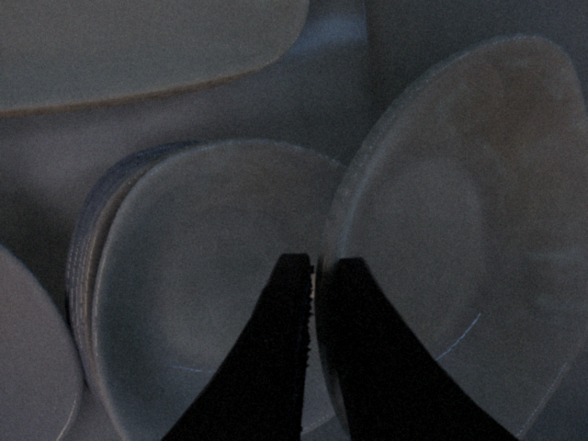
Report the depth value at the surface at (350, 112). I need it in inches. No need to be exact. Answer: The camera is 12 in from the surface at (350, 112).
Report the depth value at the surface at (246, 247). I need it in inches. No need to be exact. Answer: The camera is 9 in from the surface at (246, 247).
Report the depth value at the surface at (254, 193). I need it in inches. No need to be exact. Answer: The camera is 9 in from the surface at (254, 193).
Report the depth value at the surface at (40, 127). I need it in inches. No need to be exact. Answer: The camera is 9 in from the surface at (40, 127).
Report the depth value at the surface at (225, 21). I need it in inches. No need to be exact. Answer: The camera is 9 in from the surface at (225, 21).
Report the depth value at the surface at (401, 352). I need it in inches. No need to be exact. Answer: The camera is 3 in from the surface at (401, 352).
